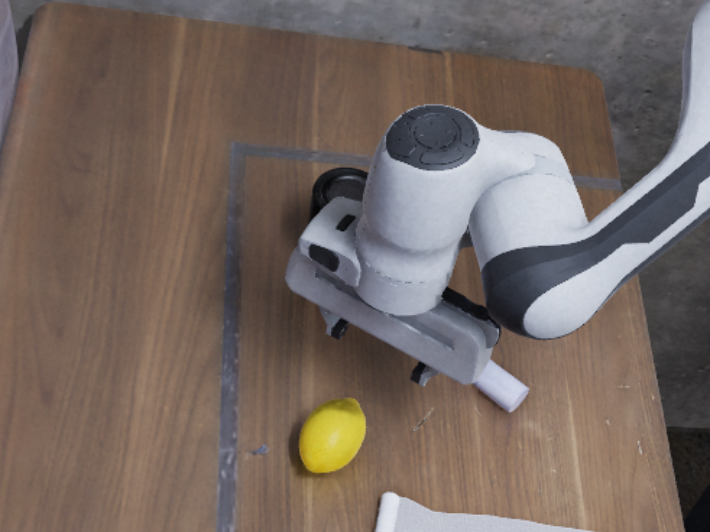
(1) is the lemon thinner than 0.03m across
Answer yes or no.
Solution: No.
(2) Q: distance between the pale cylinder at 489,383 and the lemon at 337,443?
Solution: Approximately 0.20m.
